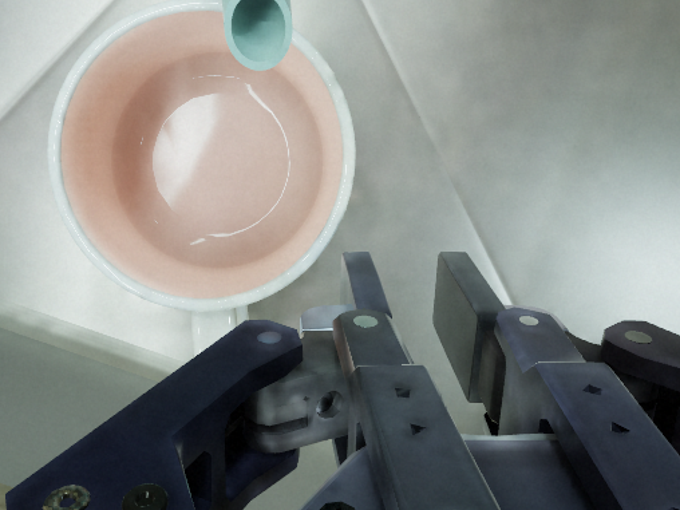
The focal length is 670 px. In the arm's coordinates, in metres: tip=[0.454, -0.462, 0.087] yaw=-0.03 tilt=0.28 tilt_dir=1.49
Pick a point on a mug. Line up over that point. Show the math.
Mug: pixel (194, 173)
Where the gripper would land: (344, 239)
Gap right in the picture ≈ -0.069 m
Gap up in the picture ≈ 0.031 m
Picture right, in the arm's axes = (cos(yaw), sin(yaw)) = (cos(-0.03), sin(-0.03)) = (1.000, -0.030)
Picture up, in the arm's axes = (-sin(yaw), cos(yaw)) = (0.030, 1.000)
Move = gap right × picture right + gap up × picture up = -0.069 × (1.000, -0.030) + 0.031 × (0.030, 1.000) = (-0.068, 0.033) m
Target = tip + move = (0.454, -0.462) + (-0.068, 0.033) = (0.386, -0.429) m
Length of the move = √((-0.068)² + 0.033²) = 0.076 m
Already lined up (within 0.02 m)? 0.076 ≥ 0.02, so no
